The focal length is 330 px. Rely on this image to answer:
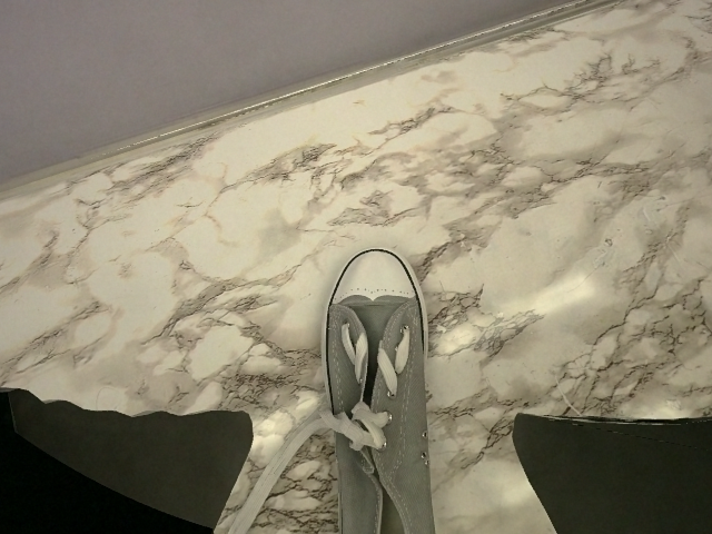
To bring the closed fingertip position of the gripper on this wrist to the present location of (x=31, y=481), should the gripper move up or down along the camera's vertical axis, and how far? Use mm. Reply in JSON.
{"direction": "up", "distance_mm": 38}

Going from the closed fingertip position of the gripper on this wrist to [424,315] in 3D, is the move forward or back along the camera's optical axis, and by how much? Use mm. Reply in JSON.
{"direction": "forward", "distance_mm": 165}

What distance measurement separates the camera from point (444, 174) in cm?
34.9

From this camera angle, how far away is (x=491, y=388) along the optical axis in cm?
27.1

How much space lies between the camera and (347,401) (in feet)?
0.798

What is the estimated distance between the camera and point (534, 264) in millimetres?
304

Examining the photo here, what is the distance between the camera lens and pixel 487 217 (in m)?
0.326

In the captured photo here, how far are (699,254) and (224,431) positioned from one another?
16.29 inches

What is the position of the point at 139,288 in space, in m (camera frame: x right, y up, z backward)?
(-0.210, -0.021, -0.338)

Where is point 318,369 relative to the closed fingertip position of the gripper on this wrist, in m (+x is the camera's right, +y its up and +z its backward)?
(-0.041, -0.045, -0.185)

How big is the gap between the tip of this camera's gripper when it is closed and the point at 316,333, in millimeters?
202

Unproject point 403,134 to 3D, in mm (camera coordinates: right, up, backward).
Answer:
(55, 151, -373)

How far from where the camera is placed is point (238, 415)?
0.342ft

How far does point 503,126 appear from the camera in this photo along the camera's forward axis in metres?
0.363

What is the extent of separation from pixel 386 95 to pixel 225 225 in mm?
242

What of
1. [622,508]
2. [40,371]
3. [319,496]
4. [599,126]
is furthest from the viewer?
[599,126]

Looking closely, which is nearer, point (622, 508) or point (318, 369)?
point (622, 508)

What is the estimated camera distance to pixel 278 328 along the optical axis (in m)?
0.309

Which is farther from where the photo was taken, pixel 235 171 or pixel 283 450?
pixel 235 171

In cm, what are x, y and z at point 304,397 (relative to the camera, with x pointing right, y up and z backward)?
(-4.3, -11.2, -28.5)

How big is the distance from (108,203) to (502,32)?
1.738ft

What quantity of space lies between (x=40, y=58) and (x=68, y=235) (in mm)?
165

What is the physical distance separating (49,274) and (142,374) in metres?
0.156

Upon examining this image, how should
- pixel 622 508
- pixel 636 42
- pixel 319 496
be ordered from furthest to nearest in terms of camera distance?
pixel 636 42 > pixel 319 496 > pixel 622 508

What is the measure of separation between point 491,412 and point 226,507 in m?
0.222

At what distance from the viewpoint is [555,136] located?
35.1cm

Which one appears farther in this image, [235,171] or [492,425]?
[235,171]
